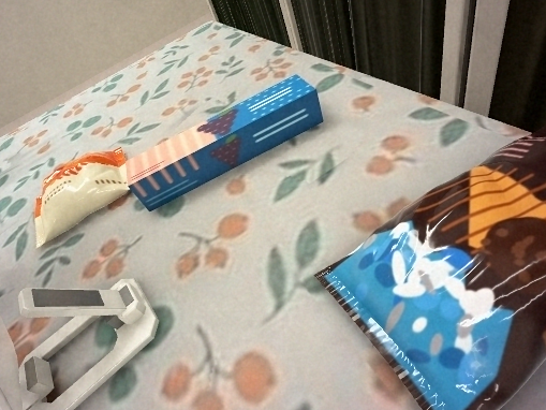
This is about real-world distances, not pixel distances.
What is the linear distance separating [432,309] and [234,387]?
12.5 cm

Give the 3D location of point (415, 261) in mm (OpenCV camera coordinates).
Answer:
(76, 30, 187)

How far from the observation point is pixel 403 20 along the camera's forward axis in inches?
15.47

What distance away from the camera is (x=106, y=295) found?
0.244 m

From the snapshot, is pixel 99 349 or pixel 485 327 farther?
pixel 99 349

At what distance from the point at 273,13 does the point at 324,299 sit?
2.851 ft

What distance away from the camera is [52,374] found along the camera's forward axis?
9.81 inches

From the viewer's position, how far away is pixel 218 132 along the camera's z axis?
0.327m

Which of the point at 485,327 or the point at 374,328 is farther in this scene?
the point at 374,328

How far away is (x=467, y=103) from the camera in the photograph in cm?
35.2

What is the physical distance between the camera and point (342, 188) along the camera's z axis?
0.948 ft

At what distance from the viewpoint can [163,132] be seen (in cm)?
44.3

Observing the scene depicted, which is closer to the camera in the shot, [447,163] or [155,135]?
[447,163]

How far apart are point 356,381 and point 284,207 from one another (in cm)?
14.2

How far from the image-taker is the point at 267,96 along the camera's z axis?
34.6cm

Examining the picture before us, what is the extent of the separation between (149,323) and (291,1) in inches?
30.69

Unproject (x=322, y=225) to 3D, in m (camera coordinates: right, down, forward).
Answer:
(0.039, 0.016, 0.270)

